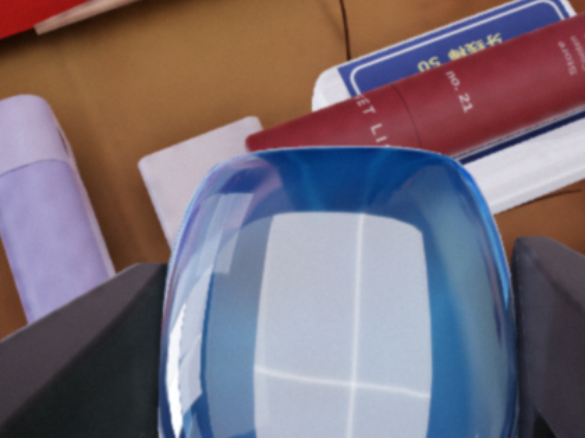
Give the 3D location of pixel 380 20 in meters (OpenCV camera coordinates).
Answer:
(0.026, -0.058, 0.314)

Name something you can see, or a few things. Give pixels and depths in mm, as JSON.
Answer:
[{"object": "blue small bottle", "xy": [347, 430], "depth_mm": 76}, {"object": "dark red cylinder tube", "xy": [488, 106], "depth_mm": 253}, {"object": "lavender tube", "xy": [61, 217], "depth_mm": 255}]

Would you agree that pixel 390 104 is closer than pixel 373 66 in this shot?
Yes

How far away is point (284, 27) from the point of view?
0.315 meters

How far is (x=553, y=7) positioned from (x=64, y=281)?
14.6 cm

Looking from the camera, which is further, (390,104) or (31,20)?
(31,20)

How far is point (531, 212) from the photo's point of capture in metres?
0.287

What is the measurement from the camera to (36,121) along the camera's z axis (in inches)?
10.53

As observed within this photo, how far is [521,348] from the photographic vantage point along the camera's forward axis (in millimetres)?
78

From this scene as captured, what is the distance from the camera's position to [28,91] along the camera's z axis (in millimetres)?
311

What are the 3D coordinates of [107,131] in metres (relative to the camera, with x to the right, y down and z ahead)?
(-0.051, -0.024, 0.304)

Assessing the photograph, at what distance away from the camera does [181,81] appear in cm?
30.9

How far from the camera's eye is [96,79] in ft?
1.021

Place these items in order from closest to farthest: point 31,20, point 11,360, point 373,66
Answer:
1. point 11,360
2. point 373,66
3. point 31,20

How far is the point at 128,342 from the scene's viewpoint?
7.0 cm

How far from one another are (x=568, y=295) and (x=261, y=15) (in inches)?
10.40

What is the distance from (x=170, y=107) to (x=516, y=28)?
98 millimetres

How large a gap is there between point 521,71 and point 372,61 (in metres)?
0.044
